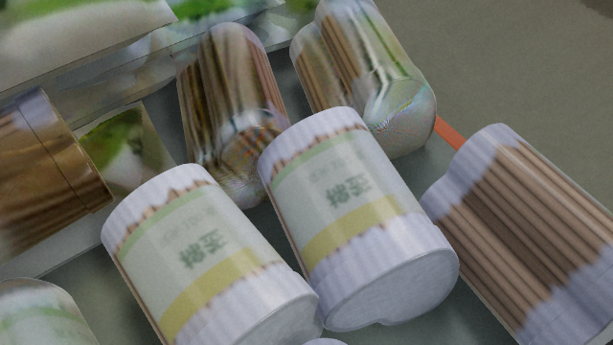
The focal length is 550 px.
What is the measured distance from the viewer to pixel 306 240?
0.631ft

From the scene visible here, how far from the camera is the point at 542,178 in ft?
0.604

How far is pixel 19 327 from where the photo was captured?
0.592 ft

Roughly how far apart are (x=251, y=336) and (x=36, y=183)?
0.109 metres

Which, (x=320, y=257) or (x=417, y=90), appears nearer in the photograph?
(x=320, y=257)

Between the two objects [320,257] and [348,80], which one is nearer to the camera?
[320,257]

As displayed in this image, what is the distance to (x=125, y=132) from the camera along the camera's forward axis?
26.2 cm

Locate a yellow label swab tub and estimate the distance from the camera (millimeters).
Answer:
(352, 191), 192 millimeters

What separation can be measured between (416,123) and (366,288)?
9.5cm

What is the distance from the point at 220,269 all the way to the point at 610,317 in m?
0.119

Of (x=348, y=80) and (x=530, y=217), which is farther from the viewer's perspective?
(x=348, y=80)

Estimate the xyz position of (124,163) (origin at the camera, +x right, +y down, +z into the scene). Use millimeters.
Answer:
(-83, -4, 249)

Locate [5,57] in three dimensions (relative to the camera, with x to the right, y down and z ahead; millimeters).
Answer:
(-107, -41, 195)

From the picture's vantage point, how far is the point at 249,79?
235 mm

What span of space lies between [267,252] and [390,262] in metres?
0.041

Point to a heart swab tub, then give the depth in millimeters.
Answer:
[517,203], 185 millimeters

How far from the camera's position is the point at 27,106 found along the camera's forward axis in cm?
21.1

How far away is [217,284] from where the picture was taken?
175 millimetres

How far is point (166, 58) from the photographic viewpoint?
0.967 ft
